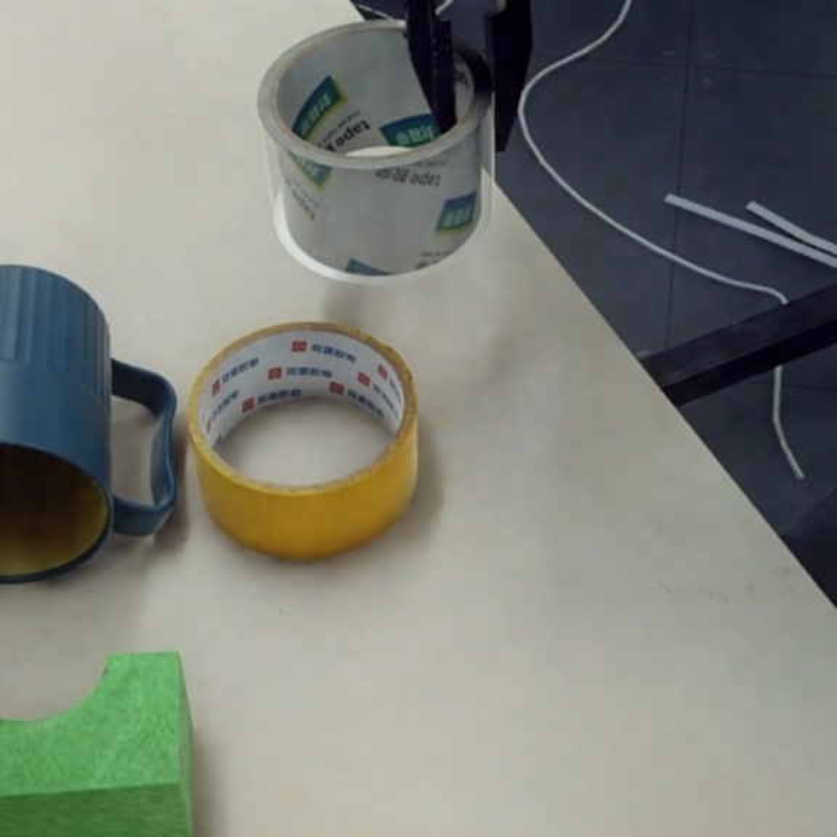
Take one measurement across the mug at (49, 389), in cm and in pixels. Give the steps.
Real span ~ 11.8 cm
Edges: (14, 583), (70, 280)
Apparent span = sqrt((70 - 14)**2 + (583 - 280)**2) = 308 px
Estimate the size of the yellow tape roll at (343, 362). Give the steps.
Real span ~ 9.5 cm
Edges: (302, 321), (302, 559)
Apparent span = 559 - 321 = 238 px
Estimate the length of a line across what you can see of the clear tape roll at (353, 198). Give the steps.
Real span ~ 10.7 cm
Edges: (375, 20), (375, 284)
Apparent span = 284 - 20 = 264 px
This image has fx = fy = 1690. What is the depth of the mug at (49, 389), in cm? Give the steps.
Distance from the camera = focal length * real span / apparent span = 1690 * 11.8 / 308 = 64.7 cm
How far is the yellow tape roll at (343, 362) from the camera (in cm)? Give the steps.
Distance from the camera = focal length * real span / apparent span = 1690 * 9.5 / 238 = 67.5 cm
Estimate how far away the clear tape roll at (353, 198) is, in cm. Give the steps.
Distance from the camera = focal length * real span / apparent span = 1690 * 10.7 / 264 = 68.5 cm
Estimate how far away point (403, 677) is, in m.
0.605
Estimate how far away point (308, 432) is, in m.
0.682
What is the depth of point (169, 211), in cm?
77.2
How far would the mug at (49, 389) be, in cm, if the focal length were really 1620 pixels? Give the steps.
Distance from the camera = focal length * real span / apparent span = 1620 * 11.8 / 308 = 62.1 cm
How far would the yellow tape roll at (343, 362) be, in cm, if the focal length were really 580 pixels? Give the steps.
Distance from the camera = focal length * real span / apparent span = 580 * 9.5 / 238 = 23.2 cm
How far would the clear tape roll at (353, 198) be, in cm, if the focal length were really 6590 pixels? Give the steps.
Distance from the camera = focal length * real span / apparent span = 6590 * 10.7 / 264 = 267.1 cm
